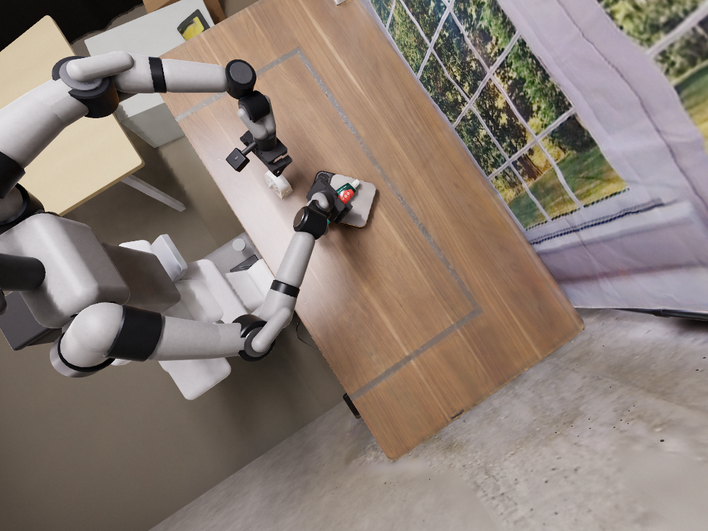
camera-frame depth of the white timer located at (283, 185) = 1037 millimeters
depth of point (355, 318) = 1076 millimeters
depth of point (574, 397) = 832 millimeters
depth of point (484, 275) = 1096 millimeters
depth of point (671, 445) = 585 millimeters
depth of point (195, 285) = 1172 millimeters
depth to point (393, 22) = 1110 millimeters
